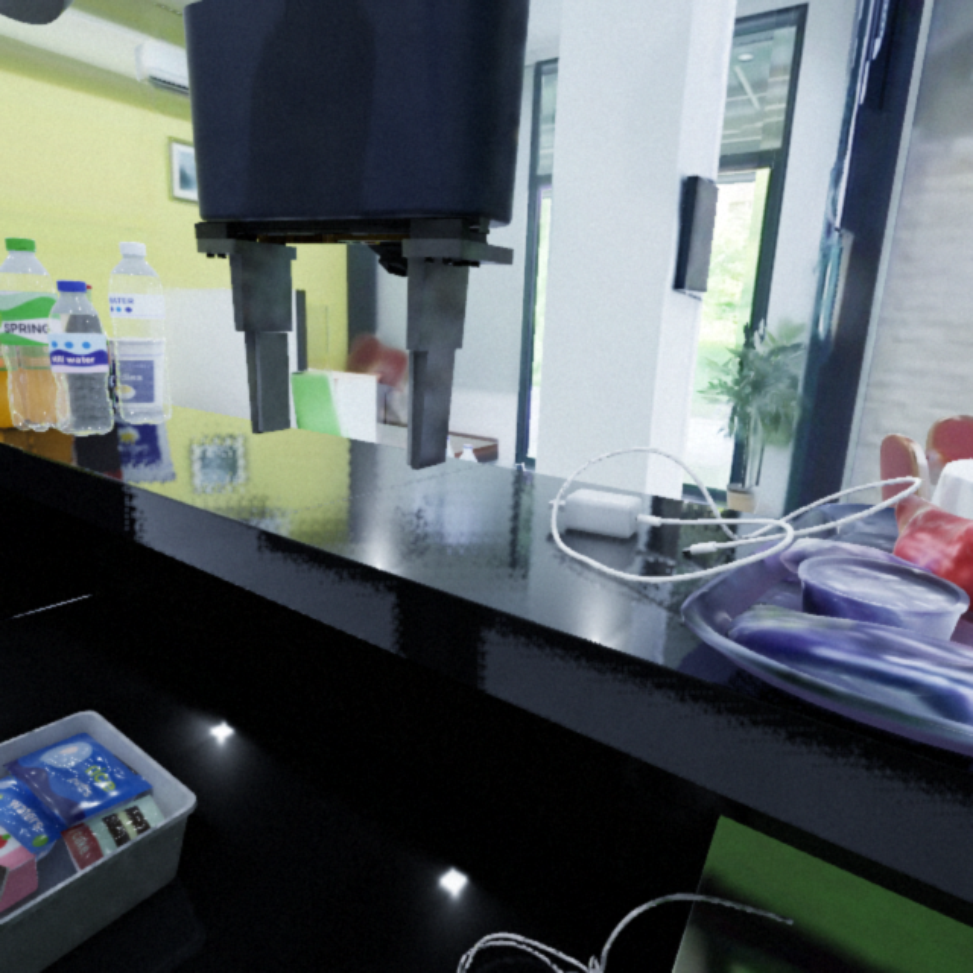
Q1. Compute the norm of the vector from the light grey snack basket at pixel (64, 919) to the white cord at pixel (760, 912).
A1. 57.4cm.

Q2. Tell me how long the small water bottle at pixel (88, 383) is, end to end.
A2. 16.9cm.

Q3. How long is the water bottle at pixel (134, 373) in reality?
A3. 21.8cm.

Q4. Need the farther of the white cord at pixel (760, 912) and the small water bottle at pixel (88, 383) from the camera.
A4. The small water bottle.

